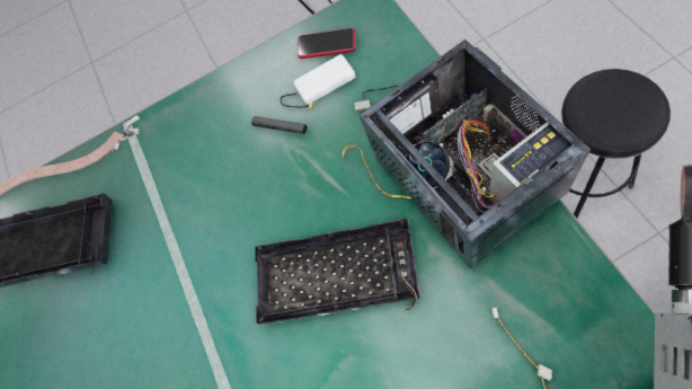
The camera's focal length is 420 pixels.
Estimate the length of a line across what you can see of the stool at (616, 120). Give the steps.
Real size: about 42.0 cm
Opposite edges: (611, 68), (624, 188)
Size in pixels = sqrt((624 - 611)^2 + (188 - 68)^2) = 121 px
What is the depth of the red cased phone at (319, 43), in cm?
116.6
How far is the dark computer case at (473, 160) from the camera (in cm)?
85.3
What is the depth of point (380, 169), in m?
1.003
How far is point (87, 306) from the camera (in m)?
0.989
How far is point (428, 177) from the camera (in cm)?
90.4
